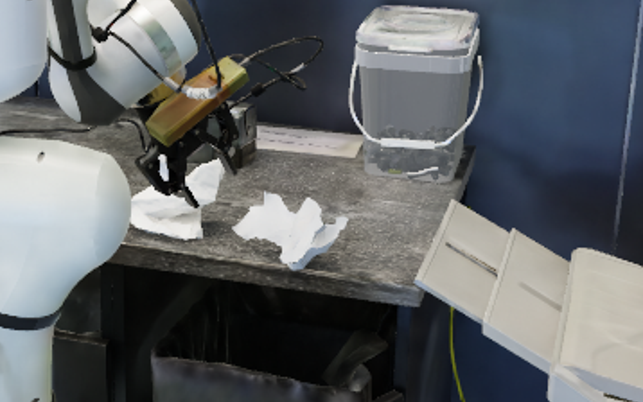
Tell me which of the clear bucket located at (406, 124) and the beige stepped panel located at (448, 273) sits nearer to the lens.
The beige stepped panel
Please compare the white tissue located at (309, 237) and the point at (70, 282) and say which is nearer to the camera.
The point at (70, 282)
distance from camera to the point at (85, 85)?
About 1.32 meters
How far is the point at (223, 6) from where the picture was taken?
About 2.32 meters
